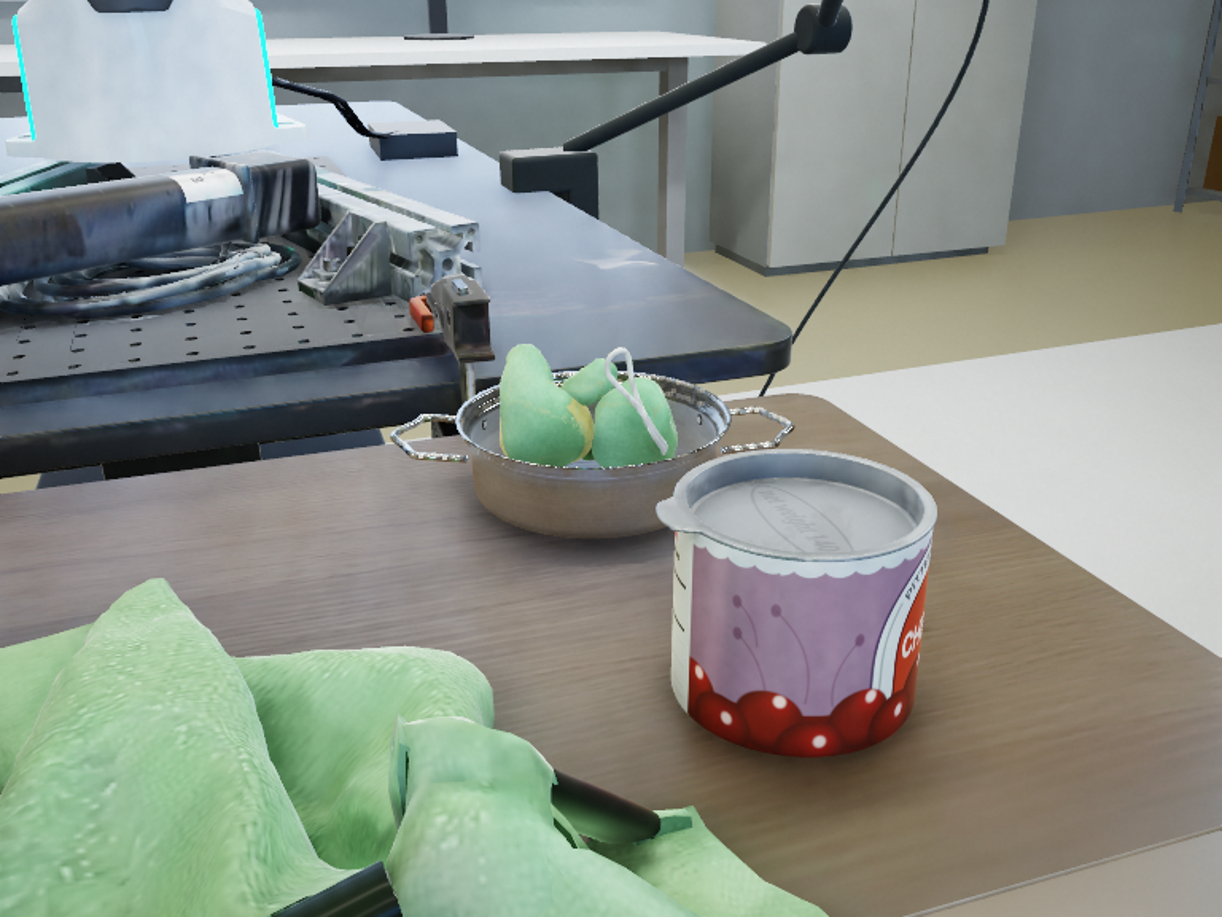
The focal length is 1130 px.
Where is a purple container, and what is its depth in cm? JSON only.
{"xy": [778, 661], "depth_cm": 26.8}
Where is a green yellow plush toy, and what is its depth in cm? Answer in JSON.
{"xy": [527, 425], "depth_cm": 39.8}
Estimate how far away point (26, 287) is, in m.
0.641
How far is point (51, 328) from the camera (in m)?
0.566
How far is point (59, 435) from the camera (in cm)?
47.2
